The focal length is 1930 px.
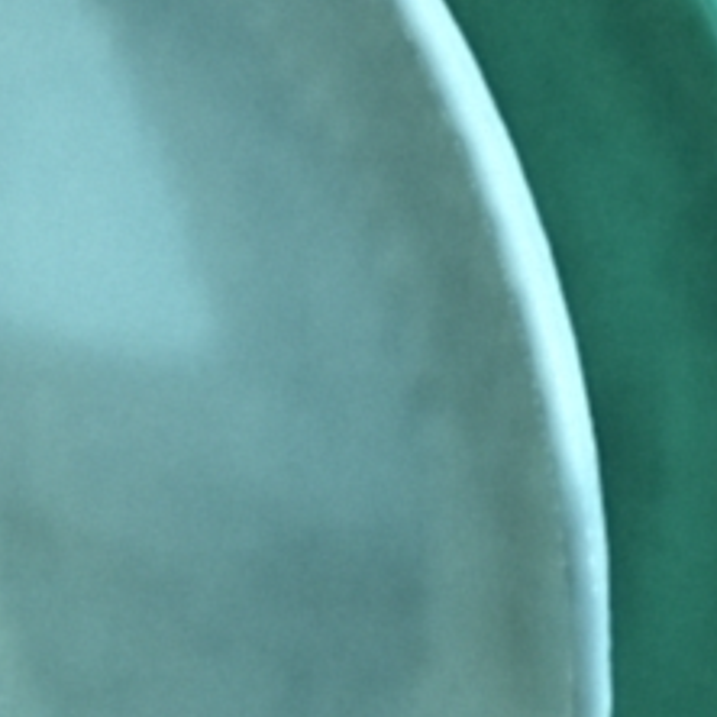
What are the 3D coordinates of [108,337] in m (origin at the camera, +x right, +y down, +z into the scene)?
(-0.018, -0.002, 0.142)

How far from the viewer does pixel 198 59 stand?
0.422 ft

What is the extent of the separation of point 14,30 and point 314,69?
0.097ft

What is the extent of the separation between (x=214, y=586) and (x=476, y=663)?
24 mm

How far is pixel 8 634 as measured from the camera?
163mm

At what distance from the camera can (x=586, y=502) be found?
0.098 meters

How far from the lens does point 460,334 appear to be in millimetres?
119

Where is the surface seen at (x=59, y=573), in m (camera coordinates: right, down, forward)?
(-0.024, 0.017, 0.155)

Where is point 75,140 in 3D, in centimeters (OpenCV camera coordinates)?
(-2.0, -1.6, 13.9)

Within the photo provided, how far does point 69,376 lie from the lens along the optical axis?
14.7cm

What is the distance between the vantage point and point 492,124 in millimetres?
99

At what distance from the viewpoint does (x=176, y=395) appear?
13.9cm

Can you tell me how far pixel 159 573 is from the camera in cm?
14.6

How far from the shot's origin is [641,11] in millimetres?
136
